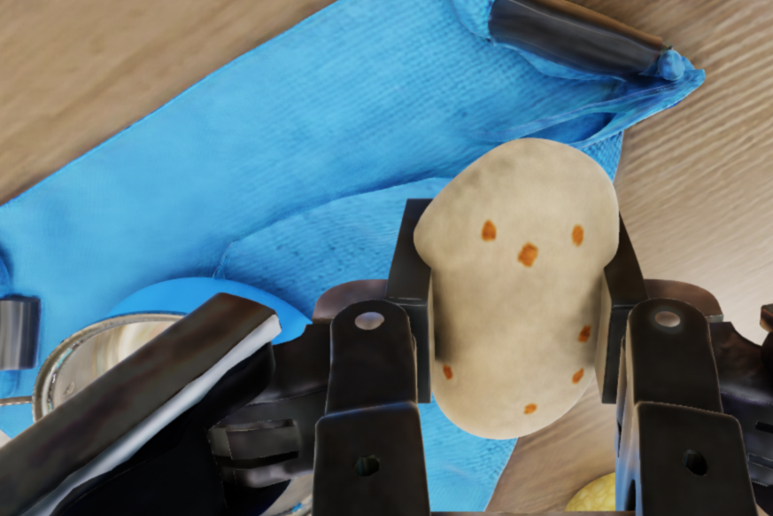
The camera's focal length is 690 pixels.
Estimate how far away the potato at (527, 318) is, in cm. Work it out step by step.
Real size ≈ 5.4 cm
Edges: (505, 142), (541, 428)
Size in the image = sqrt((541 - 505)^2 + (428 - 142)^2) = 288 px
Depth = focal length * real size / size in the image = 690 * 5.4 / 288 = 12.9 cm
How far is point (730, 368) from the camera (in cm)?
10.0
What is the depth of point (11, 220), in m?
0.22
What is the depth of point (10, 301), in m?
0.23
